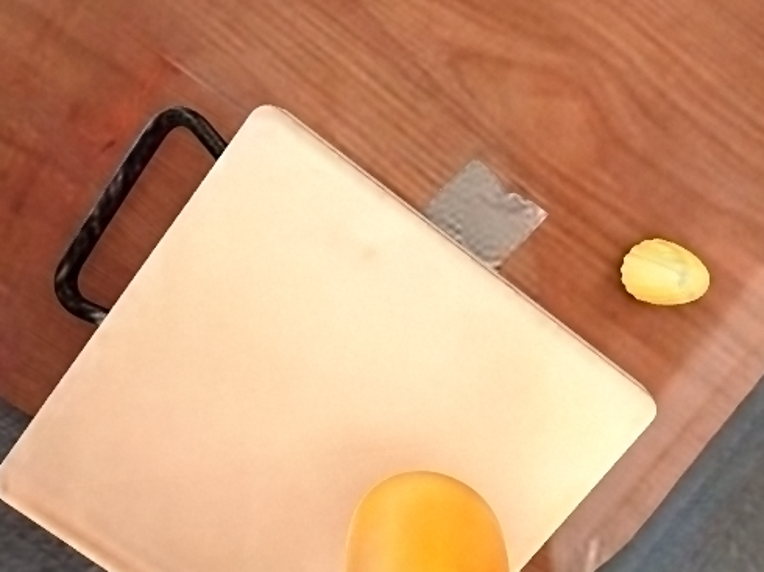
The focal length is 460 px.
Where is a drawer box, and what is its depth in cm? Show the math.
Position in the image: (150, 430)
Opposite edges: (145, 261), (542, 544)
Size in the image = sqrt((542 - 145)^2 + (544 - 261)^2) = 488 px
Real size: about 14.3 cm
Depth = focal length * real size / size in the image = 460 * 14.3 / 488 = 13.5 cm
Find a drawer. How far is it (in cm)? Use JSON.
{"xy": [139, 153], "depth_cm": 18.6}
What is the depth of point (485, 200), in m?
0.226
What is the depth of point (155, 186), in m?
0.226
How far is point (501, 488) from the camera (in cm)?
13.8
